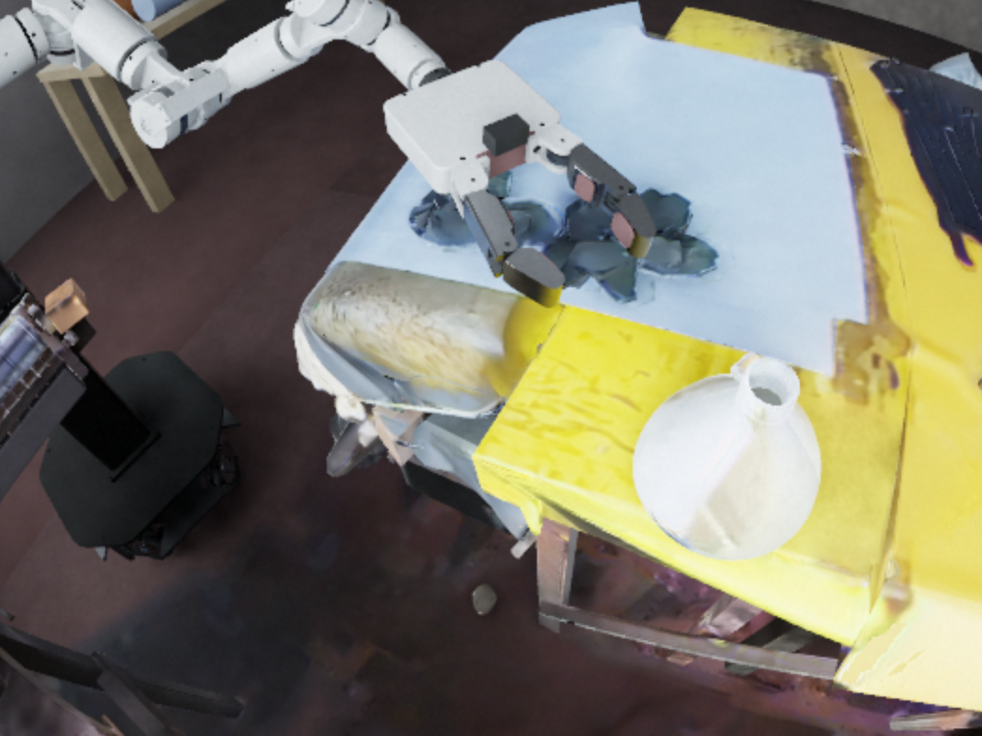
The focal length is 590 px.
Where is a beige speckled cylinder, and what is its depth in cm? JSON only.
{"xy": [472, 333], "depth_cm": 62.8}
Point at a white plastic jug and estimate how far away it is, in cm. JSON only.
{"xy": [716, 459], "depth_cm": 38.7}
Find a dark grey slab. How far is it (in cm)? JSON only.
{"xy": [601, 265], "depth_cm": 52.2}
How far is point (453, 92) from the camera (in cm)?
59.3
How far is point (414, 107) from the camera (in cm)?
58.5
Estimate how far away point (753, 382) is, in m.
0.379
